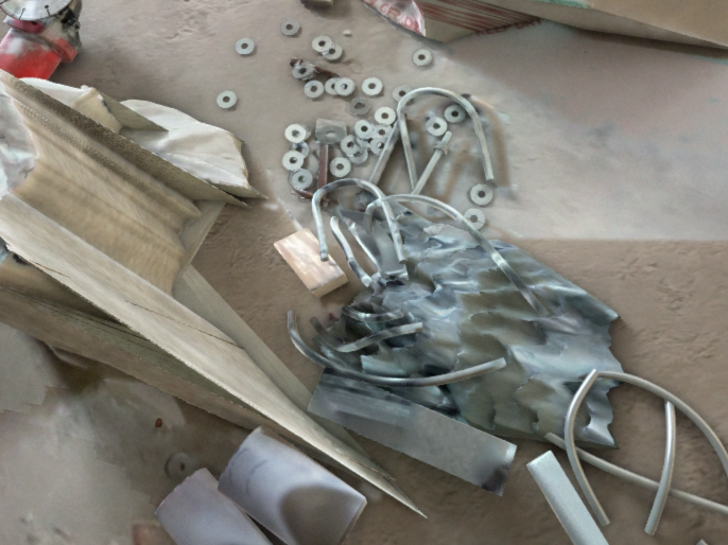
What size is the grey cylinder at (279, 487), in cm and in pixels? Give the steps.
Real size ≈ 13.0 cm
Edges: (233, 454), (347, 536)
Size in pixels = √((347 - 233)² + (536 - 454)²) = 140 px
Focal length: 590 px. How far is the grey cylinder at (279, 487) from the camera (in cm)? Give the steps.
Distance = focal length × real size / size in pixels = 590 × 13.0 / 140 = 54.8 cm
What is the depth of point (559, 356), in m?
0.63
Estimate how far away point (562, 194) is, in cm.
71.5
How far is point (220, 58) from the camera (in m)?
0.80
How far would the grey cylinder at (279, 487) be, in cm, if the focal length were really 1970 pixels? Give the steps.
Distance = focal length × real size / size in pixels = 1970 × 13.0 / 140 = 182.9 cm
